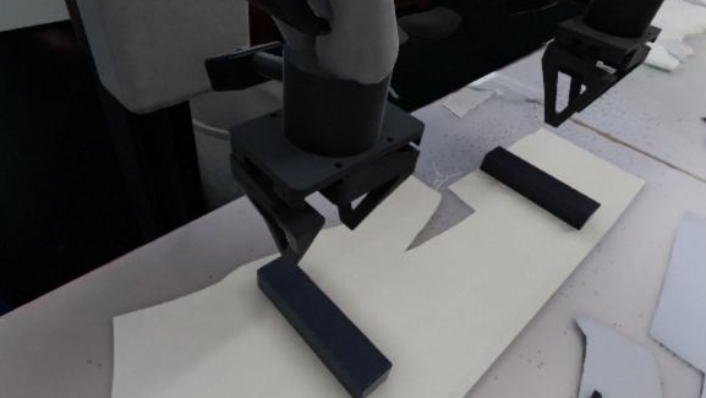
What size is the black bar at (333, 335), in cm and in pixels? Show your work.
Real span ~ 14.4 cm
Endpoints: (270, 262), (377, 387)
Apparent span = sqrt((377 - 270)**2 + (387 - 262)**2) = 165 px
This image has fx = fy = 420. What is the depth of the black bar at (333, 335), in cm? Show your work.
Depth = focal length * real span / apparent span = 420 * 14.4 / 165 = 36.7 cm
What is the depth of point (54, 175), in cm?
161.3
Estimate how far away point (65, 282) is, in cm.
128.7
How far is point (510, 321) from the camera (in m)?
0.411
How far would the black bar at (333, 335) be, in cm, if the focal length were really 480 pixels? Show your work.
Depth = focal length * real span / apparent span = 480 * 14.4 / 165 = 41.9 cm
